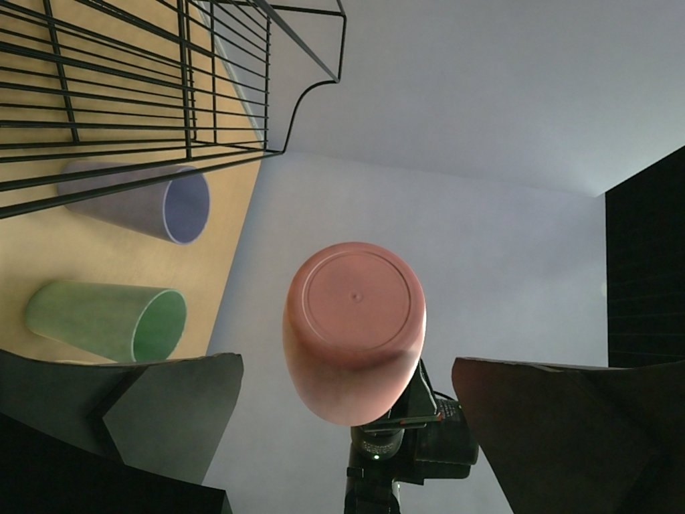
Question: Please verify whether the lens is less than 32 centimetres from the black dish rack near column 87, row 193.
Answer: Yes

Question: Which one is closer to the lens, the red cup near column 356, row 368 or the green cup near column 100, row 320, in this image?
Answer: The red cup

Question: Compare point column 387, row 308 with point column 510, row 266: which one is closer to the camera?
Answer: Point column 387, row 308

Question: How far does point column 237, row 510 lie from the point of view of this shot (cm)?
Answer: 67.4 centimetres

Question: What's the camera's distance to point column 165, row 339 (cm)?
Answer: 35.9 centimetres

